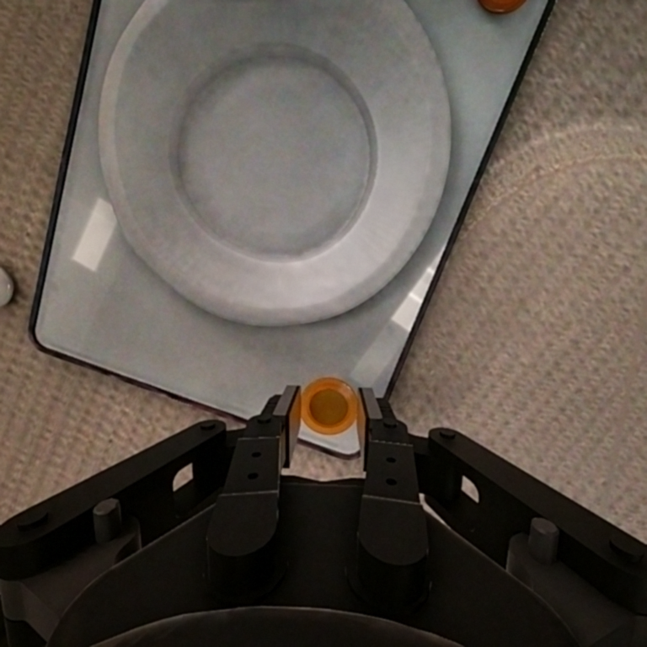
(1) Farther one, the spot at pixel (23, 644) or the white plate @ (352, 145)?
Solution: white plate @ (352, 145)
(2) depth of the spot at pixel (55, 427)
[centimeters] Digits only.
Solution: 21.6
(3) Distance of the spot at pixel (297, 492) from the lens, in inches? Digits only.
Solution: 3.1
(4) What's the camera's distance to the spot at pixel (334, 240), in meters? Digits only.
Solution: 0.181
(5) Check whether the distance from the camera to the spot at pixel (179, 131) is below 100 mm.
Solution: No.
